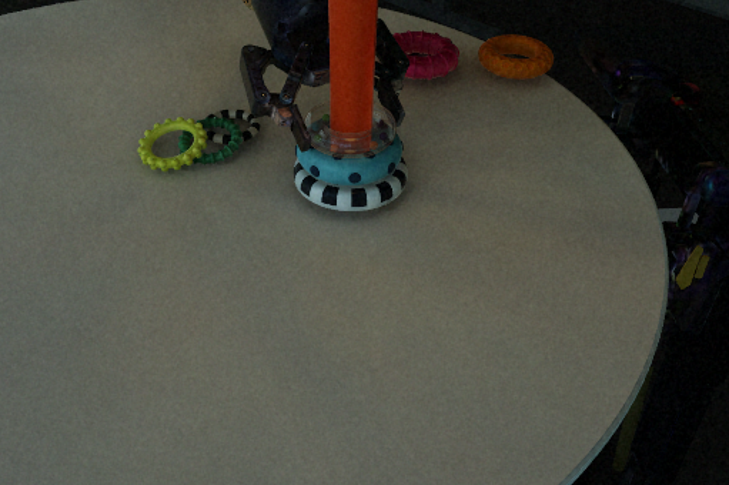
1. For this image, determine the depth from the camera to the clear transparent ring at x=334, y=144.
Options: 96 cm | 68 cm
68 cm
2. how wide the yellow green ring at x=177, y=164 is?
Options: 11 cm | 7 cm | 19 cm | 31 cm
7 cm
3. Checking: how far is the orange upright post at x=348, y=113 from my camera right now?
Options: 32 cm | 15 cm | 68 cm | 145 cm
68 cm
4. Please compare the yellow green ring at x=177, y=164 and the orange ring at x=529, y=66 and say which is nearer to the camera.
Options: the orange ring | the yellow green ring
the yellow green ring
